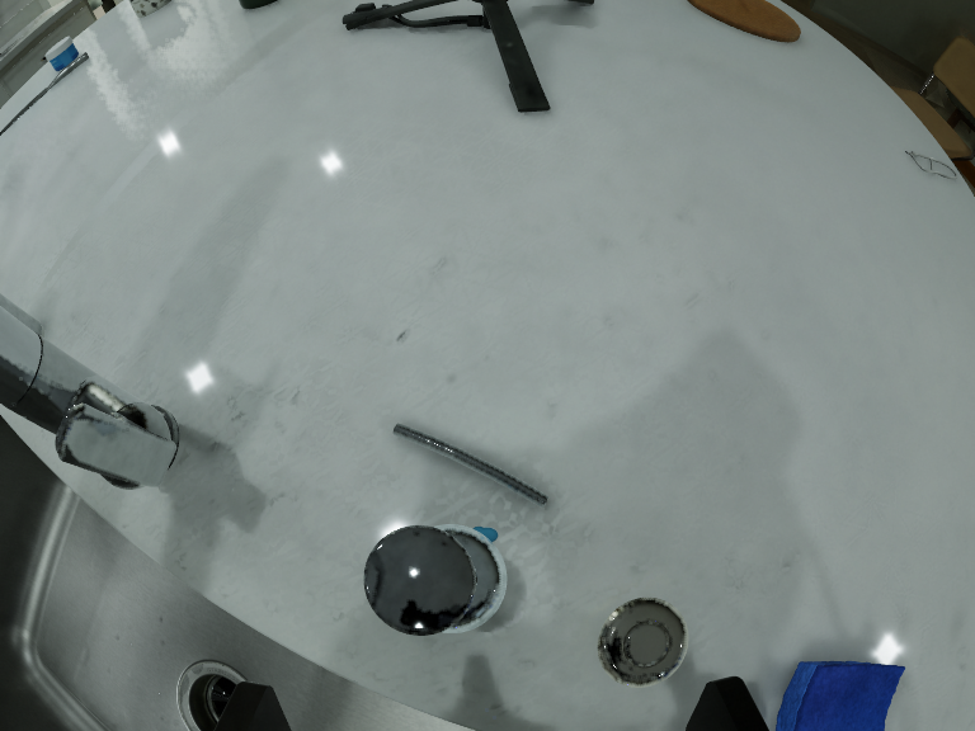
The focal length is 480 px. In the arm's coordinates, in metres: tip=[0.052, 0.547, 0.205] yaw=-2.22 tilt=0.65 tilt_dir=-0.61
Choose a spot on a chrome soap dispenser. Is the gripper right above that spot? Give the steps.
Chrome soap dispenser: at (411, 579)
Spot straight below the gripper: (496, 622)
Gap right in the image ≈ -0.027 m
Gap up in the image ≈ 0.022 m
Image right, in the arm's axes = (cos(yaw), sin(yaw)) = (cos(-2.22), sin(-2.22)) = (-0.605, -0.797)
Image up, in the arm's axes = (-sin(yaw), cos(yaw)) = (0.797, -0.605)
Move = gap right × image right + gap up × image up = -0.027 × (-0.605, -0.797) + 0.022 × (0.797, -0.605) = (0.034, 0.008) m
Target = tip + move = (0.052, 0.547) + (0.034, 0.008) = (0.086, 0.555) m
Distance to move = √(0.034² + 0.008²) = 0.035 m
Lined up (within 0.02 m)? 0.035 ≥ 0.02, so no
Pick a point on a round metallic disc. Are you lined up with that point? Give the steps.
Round metallic disc: at (651, 642)
Spot straight below the gripper: (496, 622)
Gap right in the image ≈ 0.074 m
Gap up in the image ≈ -0.014 m
Image right, in the arm's axes = (cos(yaw), sin(yaw)) = (cos(-2.22), sin(-2.22)) = (-0.605, -0.797)
Image up, in the arm's axes = (-sin(yaw), cos(yaw)) = (0.797, -0.605)
Move = gap right × image right + gap up × image up = 0.074 × (-0.605, -0.797) + (-0.014) × (0.797, -0.605) = (-0.056, -0.051) m
Target = tip + move = (0.052, 0.547) + (-0.056, -0.051) = (-0.004, 0.496) m
Distance to move = √((-0.056)² + (-0.051)²) = 0.076 m
Lined up (within 0.02 m)? 0.076 ≥ 0.02, so no
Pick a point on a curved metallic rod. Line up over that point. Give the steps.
Curved metallic rod: at (484, 466)
Spot straight below the gripper: (496, 622)
Gap right in the image ≈ -0.006 m
Gap up in the image ≈ 0.077 m
Image right, in the arm's axes = (cos(yaw), sin(yaw)) = (cos(-2.22), sin(-2.22)) = (-0.605, -0.797)
Image up, in the arm's axes = (-sin(yaw), cos(yaw)) = (0.797, -0.605)
Move = gap right × image right + gap up × image up = -0.006 × (-0.605, -0.797) + 0.077 × (0.797, -0.605) = (0.065, -0.042) m
Target = tip + move = (0.052, 0.547) + (0.065, -0.042) = (0.117, 0.505) m
Distance to move = √(0.065² + (-0.042)²) = 0.077 m
Already lined up (within 0.02 m)? 0.077 ≥ 0.02, so no
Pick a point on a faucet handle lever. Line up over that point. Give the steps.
Faucet handle lever: at (123, 437)
Spot straight below the gripper: (496, 622)
Gap right in the image ≈ -0.146 m
Gap up in the image ≈ 0.062 m
Image right, in the arm's axes = (cos(yaw), sin(yaw)) = (cos(-2.22), sin(-2.22)) = (-0.605, -0.797)
Image up, in the arm's axes = (-sin(yaw), cos(yaw)) = (0.797, -0.605)
Move = gap right × image right + gap up × image up = -0.146 × (-0.605, -0.797) + 0.062 × (0.797, -0.605) = (0.138, 0.079) m
Target = tip + move = (0.052, 0.547) + (0.138, 0.079) = (0.190, 0.626) m
Distance to move = √(0.138² + 0.079²) = 0.159 m
Already lined up (within 0.02 m)? 0.159 ≥ 0.02, so no
